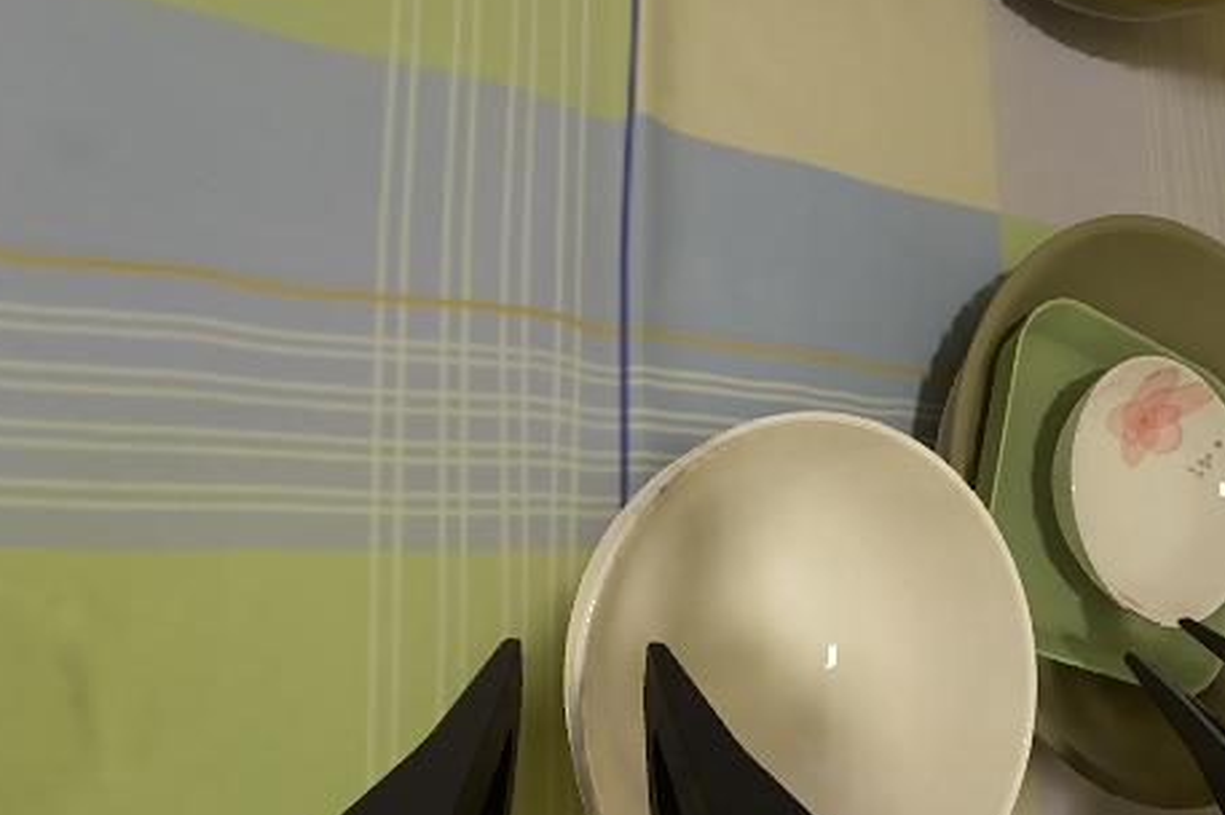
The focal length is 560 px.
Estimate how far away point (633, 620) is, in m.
0.166
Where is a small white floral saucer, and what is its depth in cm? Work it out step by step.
Location: (1119, 473)
Edges: (1151, 357), (1151, 624)
Size in the image = 624 - 357 = 267 px
Real size: about 10.0 cm
Depth = focal length * real size / size in the image = 560 * 10.0 / 267 = 21.0 cm
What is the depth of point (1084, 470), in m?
0.221
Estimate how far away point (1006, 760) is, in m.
0.142
